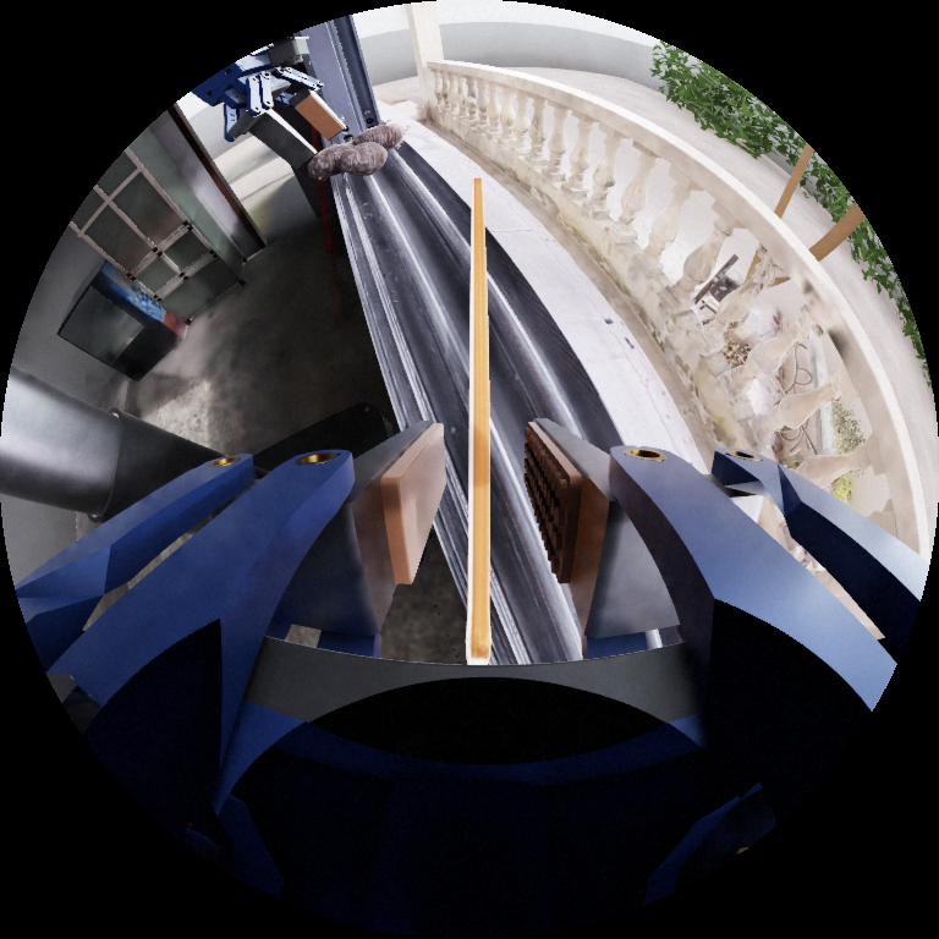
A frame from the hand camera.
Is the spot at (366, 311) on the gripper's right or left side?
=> left
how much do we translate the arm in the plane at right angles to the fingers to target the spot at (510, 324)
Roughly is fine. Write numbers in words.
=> right one centimetre and up five centimetres
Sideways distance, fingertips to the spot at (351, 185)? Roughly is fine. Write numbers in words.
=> left twelve centimetres
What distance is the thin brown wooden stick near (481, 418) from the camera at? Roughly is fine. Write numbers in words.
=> twelve centimetres
